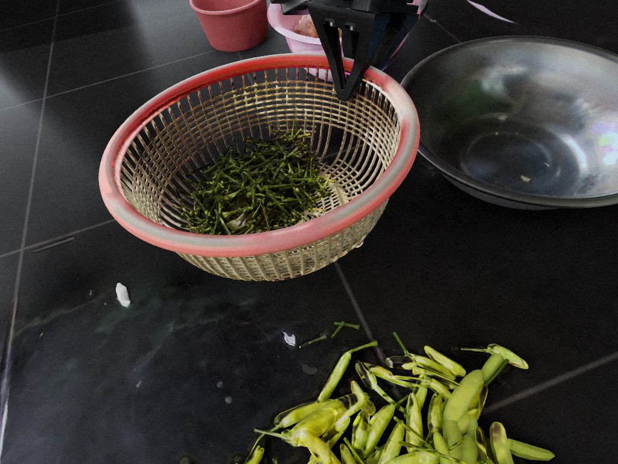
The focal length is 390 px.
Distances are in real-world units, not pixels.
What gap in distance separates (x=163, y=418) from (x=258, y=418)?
3.20 inches

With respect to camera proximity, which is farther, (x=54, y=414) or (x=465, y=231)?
(x=465, y=231)

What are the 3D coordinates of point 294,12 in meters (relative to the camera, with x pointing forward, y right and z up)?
(0.375, -0.014, 0.211)

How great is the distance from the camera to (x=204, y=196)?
0.361 metres

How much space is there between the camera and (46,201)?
0.501m

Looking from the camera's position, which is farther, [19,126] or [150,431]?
[19,126]

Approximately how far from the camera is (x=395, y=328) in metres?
0.351

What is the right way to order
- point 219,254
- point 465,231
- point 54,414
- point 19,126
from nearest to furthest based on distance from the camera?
point 219,254
point 54,414
point 465,231
point 19,126

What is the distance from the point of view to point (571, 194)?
41.1 cm

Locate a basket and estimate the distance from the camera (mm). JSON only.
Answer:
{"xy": [272, 244], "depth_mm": 219}

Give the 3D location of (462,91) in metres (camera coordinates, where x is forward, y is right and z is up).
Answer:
(0.495, 0.196, 0.179)

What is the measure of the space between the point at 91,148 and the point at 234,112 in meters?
0.211

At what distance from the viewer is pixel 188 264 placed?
1.370 feet

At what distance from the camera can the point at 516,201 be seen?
1.081ft

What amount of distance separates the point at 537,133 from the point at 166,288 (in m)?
0.470

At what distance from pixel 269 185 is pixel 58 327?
0.258m

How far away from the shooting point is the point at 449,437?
0.902ft

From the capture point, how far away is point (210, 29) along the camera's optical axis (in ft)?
2.117
